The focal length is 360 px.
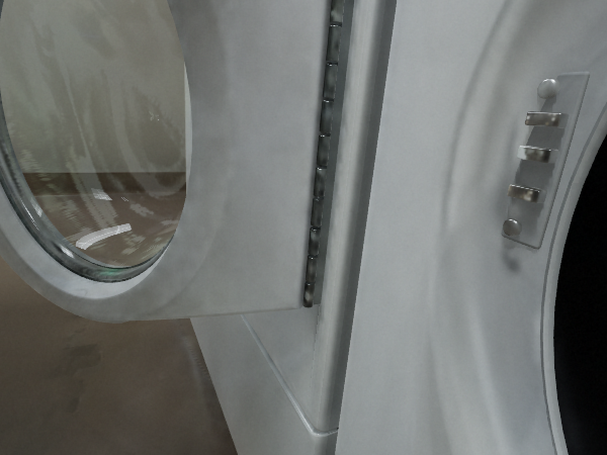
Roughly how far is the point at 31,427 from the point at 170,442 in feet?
0.850

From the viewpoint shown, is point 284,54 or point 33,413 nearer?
point 284,54

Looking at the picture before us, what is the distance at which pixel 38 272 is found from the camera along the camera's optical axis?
0.479 meters

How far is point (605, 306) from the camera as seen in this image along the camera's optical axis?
0.156 m

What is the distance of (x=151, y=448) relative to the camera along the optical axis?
0.664 metres

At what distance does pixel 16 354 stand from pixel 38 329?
10.1cm

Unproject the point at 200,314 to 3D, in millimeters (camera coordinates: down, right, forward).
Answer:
(81, -95, 342)

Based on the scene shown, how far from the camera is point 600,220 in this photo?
150 millimetres

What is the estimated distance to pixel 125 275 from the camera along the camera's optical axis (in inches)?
17.00

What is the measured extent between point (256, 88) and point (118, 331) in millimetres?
930

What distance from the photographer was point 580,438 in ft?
0.534

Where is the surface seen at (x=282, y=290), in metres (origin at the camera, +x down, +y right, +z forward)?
(0.051, -0.017, 0.297)

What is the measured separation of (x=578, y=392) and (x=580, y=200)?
8.7cm

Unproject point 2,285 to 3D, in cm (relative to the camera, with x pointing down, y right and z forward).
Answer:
(17.9, -93.1, 115.0)

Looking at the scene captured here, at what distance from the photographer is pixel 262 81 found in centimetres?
25.5

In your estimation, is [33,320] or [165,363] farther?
[33,320]

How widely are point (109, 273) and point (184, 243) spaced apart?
7.17 inches

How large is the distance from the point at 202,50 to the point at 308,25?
8.6 centimetres

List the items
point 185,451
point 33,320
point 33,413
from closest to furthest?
point 185,451
point 33,413
point 33,320

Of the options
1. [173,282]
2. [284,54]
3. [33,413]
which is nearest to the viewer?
[284,54]

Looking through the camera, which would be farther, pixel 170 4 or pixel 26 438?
pixel 26 438

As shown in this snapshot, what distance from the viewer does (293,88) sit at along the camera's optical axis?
24.9cm

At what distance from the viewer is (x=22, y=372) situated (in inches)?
32.08
